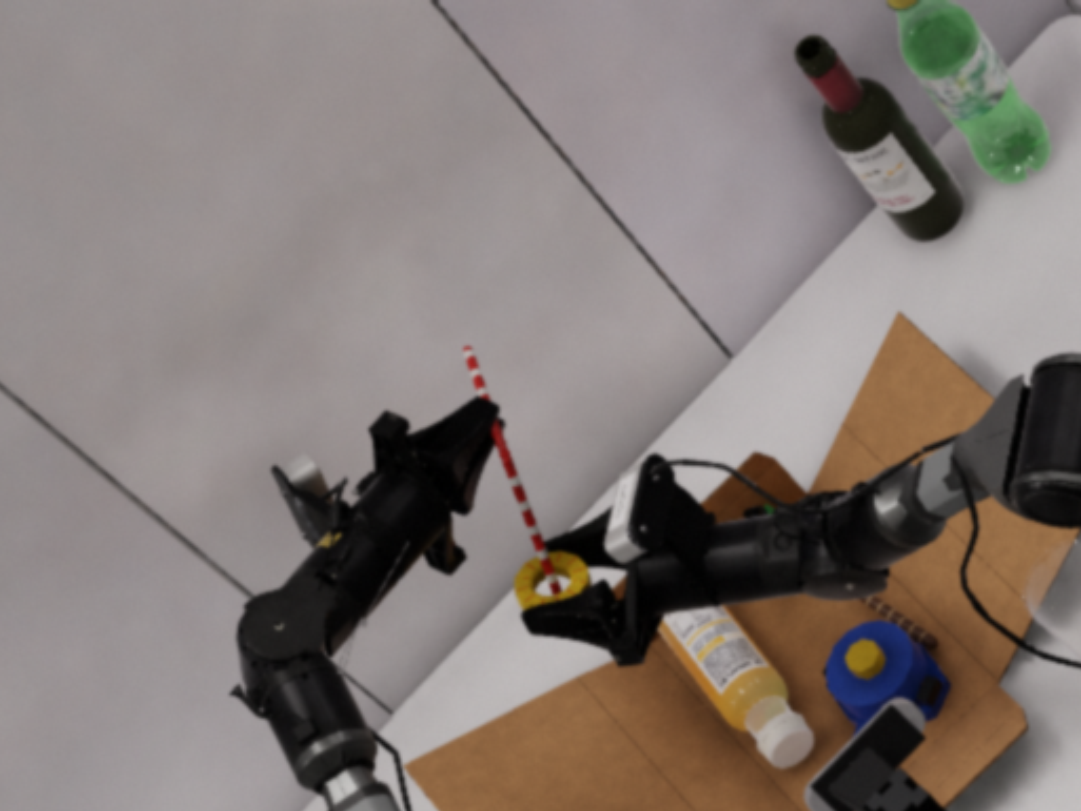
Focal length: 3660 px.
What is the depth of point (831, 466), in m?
2.87
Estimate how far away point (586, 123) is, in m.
2.75
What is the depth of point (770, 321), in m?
2.99
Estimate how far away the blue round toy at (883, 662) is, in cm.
273.5
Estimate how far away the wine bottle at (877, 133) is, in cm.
281.5
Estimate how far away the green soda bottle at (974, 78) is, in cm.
280.4
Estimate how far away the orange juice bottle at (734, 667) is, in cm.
279.9
